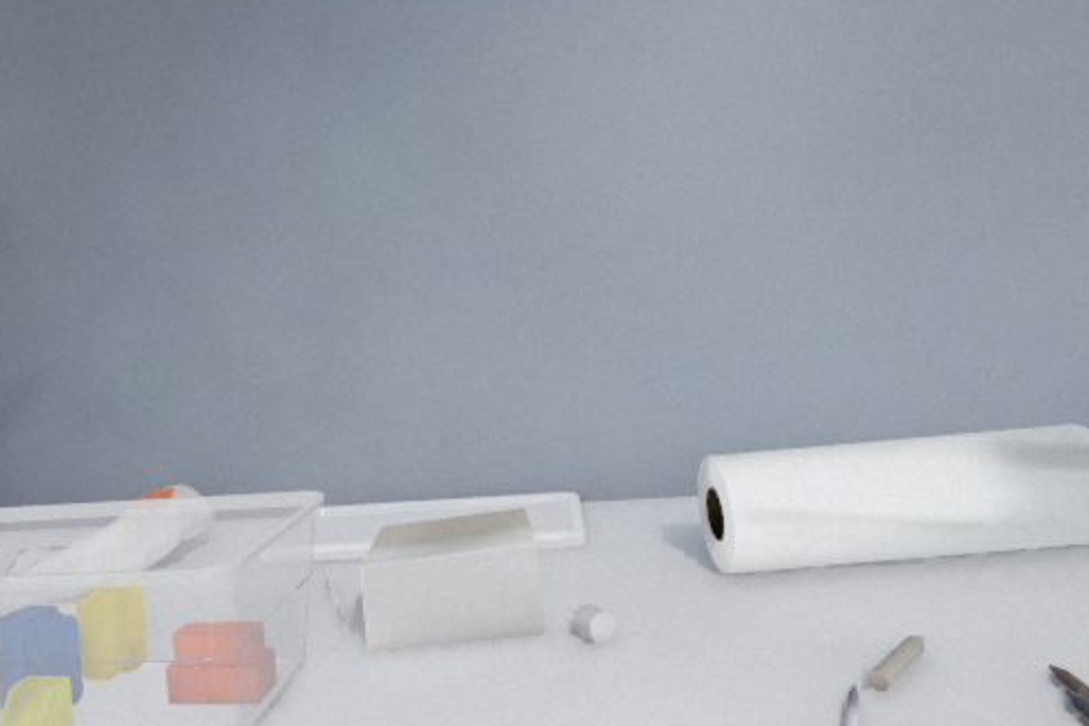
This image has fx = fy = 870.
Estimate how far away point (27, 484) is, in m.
1.184
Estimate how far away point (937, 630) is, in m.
0.575
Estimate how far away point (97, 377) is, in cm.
116.2
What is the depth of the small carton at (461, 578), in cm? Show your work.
Physical span ≈ 13.1 cm
Endpoints: (361, 588), (539, 571)
Span in pixels = sqrt((539 - 361)^2 + (588 - 571)^2) = 179 px
Distance from the camera = focal length * physical span / span in pixels = 870 * 13.1 / 179 = 63.7 cm
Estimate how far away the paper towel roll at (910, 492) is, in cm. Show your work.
Physical span ≈ 9.5 cm
Endpoints: (906, 439), (915, 557)
Span in pixels = sqrt((915 - 906)^2 + (557 - 439)^2) = 118 px
Distance from the camera = focal length * physical span / span in pixels = 870 * 9.5 / 118 = 70.0 cm
